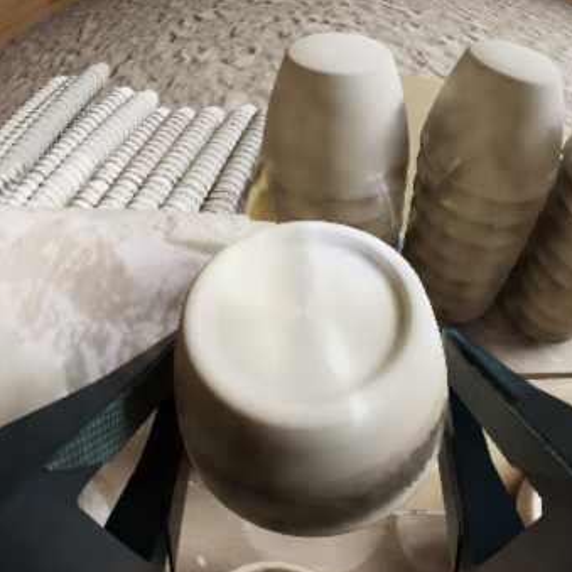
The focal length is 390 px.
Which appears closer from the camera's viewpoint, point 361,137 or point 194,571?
point 361,137

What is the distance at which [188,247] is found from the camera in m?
0.255

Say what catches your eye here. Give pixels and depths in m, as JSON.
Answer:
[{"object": "clay cup", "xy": [351, 355], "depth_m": 0.057}]

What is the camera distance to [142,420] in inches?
2.75

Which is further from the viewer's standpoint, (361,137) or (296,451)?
(361,137)

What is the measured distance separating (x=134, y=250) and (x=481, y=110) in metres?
0.230

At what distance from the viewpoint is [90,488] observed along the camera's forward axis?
17.3 centimetres

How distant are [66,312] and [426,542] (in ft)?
0.830

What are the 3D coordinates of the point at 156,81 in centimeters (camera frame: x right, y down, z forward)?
(-57.0, -83.8, 140.6)

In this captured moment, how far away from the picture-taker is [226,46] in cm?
155.0

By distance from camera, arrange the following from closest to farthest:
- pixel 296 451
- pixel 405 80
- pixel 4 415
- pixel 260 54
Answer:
pixel 296 451
pixel 4 415
pixel 405 80
pixel 260 54

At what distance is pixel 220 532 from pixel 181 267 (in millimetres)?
161

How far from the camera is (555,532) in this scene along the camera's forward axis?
0.038 metres

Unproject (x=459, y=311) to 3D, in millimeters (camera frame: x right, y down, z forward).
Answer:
(101, 17, 209)

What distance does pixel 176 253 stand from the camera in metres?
0.253

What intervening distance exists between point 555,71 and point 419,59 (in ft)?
5.264

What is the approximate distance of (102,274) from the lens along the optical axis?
249 millimetres

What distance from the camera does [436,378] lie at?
0.198 ft
